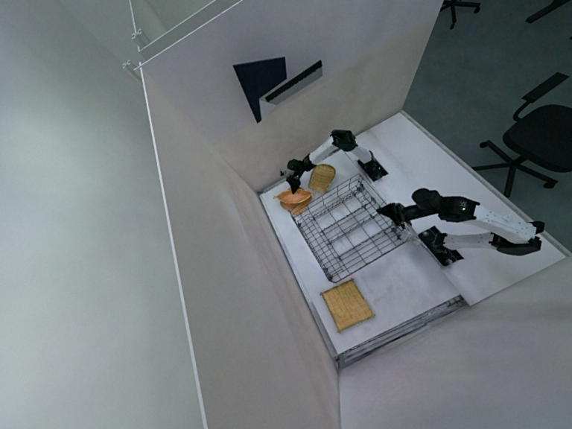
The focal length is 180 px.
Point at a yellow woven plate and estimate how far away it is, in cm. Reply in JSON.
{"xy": [319, 177], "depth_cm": 131.2}
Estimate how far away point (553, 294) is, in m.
0.670
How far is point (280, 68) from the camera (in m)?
0.738
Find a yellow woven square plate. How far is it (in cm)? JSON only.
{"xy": [351, 310], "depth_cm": 99.4}
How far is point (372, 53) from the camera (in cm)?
86.5
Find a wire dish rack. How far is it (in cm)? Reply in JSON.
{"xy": [360, 185], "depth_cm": 113.7}
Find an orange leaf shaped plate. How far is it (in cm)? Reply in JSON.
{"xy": [286, 198], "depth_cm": 126.7}
